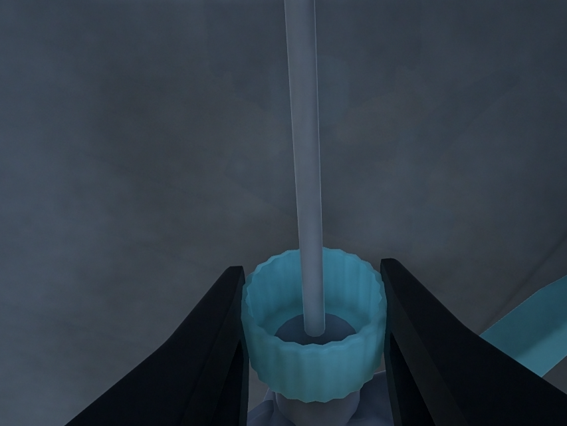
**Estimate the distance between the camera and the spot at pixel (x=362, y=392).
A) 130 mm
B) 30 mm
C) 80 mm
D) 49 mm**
A)

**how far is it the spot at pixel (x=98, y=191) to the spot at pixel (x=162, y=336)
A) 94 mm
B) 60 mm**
B)

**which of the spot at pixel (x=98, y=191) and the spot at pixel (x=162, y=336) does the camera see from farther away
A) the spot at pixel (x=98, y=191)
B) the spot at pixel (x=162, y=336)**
B)

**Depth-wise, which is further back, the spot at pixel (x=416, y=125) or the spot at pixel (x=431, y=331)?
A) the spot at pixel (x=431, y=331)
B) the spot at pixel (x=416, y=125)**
B)

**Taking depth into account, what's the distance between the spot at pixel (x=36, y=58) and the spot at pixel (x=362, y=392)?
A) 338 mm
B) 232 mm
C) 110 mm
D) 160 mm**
C)

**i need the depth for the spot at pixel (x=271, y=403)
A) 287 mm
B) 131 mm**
B)

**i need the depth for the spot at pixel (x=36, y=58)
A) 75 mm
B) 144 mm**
B)

